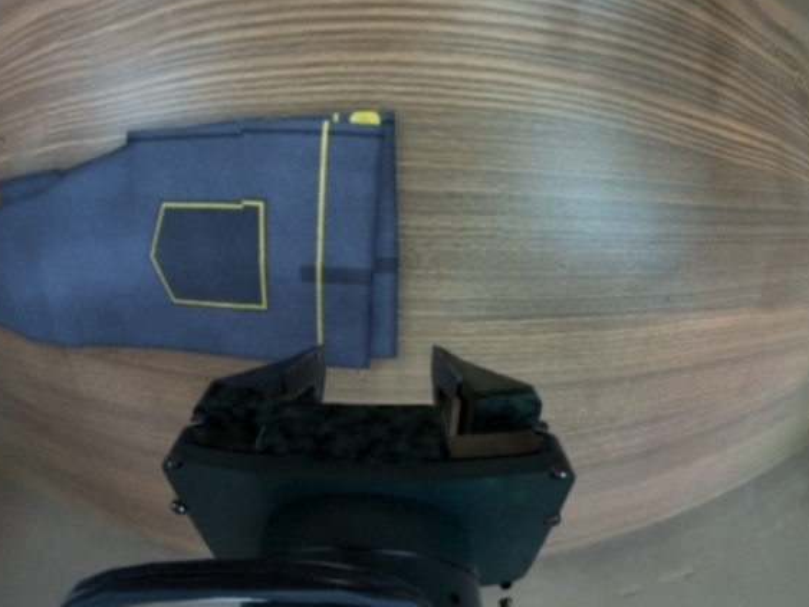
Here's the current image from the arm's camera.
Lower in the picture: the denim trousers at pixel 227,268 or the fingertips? the fingertips
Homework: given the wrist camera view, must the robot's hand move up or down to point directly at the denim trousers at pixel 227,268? up
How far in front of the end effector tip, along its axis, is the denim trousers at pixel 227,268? 1.7 in
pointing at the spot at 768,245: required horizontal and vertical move right 12.6 in and up 1.8 in
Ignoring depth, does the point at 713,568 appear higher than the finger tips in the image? no
